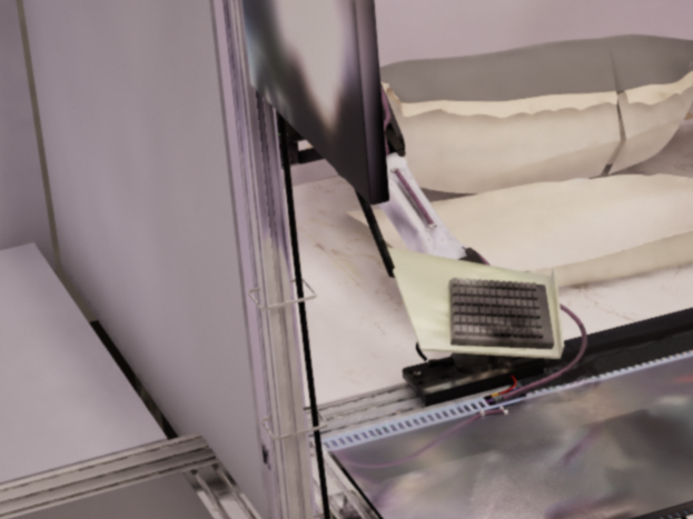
Prompt: Depth reading at the thin black strip at pixel (x=288, y=187)?
Response: 2.80 meters

Prompt: What's the camera's distance to the surface at (x=366, y=435)?
Response: 3.23 meters

Prompt: The surface at (x=2, y=263) is how far from the camera?
Response: 3.79 meters

Prompt: How far away from the viewer does the surface at (x=526, y=86) sit?
Response: 3.69 meters

Prompt: What's the distance to the surface at (x=31, y=20) from the camera position?
Response: 3.68 meters

Prompt: Estimate the camera's range to the surface at (x=16, y=307).
Response: 3.65 meters

Prompt: Taking depth into account, what's the distance between the surface at (x=511, y=509) and the thin black strip at pixel (x=288, y=187)?
Response: 0.55 meters

Prompt: Compute the depth of the surface at (x=646, y=128) in camera coordinates.
Response: 3.74 meters

